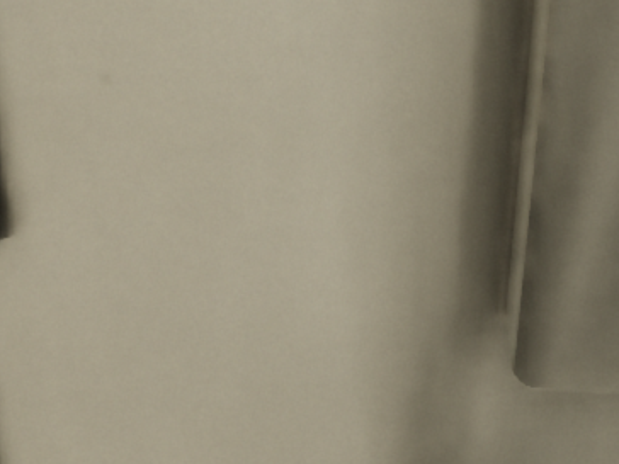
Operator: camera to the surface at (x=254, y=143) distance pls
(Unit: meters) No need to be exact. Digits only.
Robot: 0.12
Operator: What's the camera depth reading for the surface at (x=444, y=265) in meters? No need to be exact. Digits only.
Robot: 0.13
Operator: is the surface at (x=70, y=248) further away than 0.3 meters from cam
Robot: No.
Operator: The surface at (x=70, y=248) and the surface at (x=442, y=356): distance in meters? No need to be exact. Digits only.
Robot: 0.05
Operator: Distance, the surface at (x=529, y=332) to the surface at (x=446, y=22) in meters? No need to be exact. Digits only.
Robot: 0.04
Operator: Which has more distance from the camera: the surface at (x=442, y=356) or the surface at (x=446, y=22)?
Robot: surface at (x=442, y=356)
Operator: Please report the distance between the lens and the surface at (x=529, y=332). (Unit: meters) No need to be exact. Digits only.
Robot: 0.11
